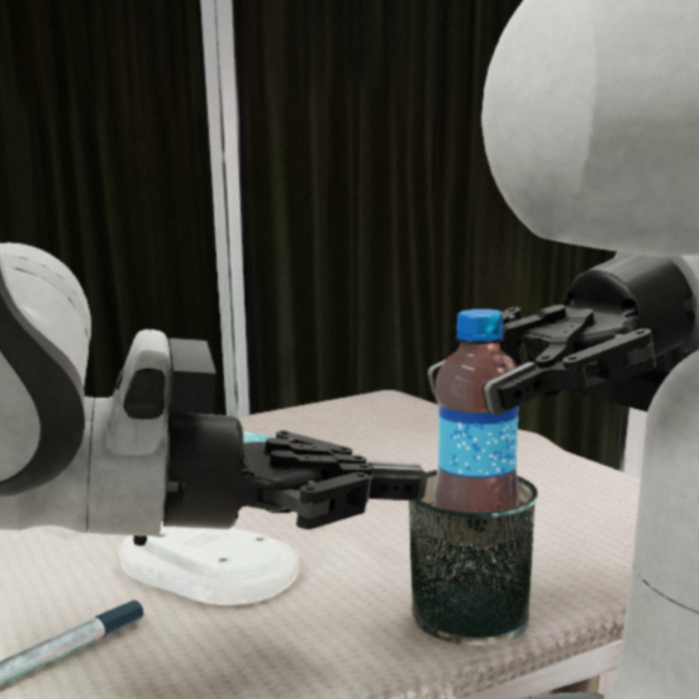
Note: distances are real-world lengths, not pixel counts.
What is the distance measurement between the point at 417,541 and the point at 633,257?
24.3 centimetres

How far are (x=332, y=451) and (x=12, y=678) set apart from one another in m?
0.263

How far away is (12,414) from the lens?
17.84 inches

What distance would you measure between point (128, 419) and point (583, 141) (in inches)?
13.21

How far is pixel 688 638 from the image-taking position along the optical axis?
1.321 ft

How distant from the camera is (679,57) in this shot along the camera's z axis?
1.080 ft

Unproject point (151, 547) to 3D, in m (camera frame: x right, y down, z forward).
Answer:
(-0.160, 0.160, 0.765)

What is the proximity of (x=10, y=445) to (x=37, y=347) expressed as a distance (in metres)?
0.049

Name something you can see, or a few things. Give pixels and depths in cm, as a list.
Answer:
- dark pen cup (437, 614): 66.7 cm
- white marker (1, 671): 59.9 cm

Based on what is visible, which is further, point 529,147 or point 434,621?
point 434,621

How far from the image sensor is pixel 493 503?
0.649 m

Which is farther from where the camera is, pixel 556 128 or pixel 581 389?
pixel 581 389

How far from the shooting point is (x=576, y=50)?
1.099ft

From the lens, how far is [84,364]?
1.748ft

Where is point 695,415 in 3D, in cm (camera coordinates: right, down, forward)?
(13.2, 2.7, 39.5)

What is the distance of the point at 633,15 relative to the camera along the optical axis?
332mm

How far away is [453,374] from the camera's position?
0.641 metres
